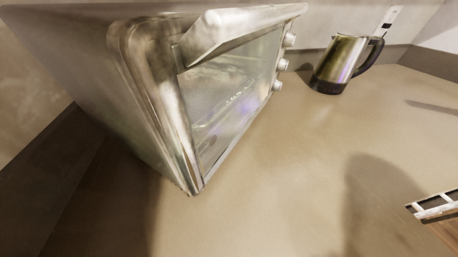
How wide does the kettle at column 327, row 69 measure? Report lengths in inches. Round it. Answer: About 7 in
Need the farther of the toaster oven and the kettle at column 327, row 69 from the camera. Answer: The kettle
